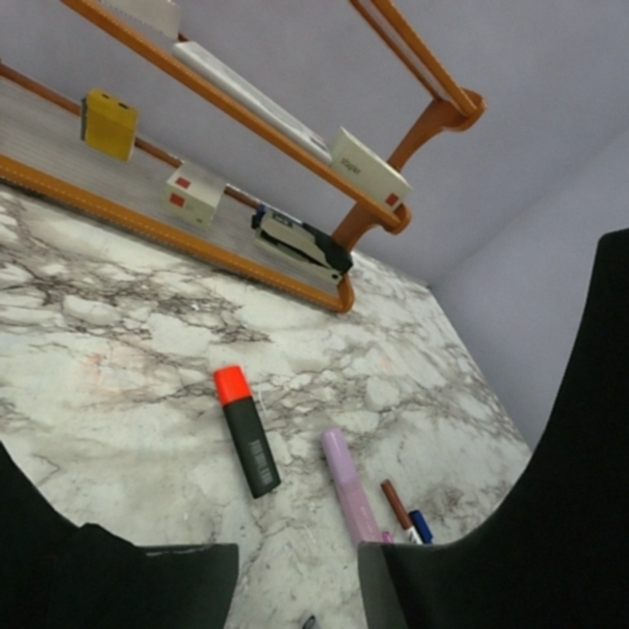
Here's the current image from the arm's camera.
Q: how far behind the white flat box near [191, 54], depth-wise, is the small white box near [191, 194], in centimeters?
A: 7.0
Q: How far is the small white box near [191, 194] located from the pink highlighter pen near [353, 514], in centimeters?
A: 36.2
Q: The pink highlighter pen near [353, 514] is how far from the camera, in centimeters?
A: 21.9
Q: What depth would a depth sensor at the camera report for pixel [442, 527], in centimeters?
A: 28.2
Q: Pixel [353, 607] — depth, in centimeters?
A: 19.2
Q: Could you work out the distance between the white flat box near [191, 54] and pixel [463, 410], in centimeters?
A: 59.4
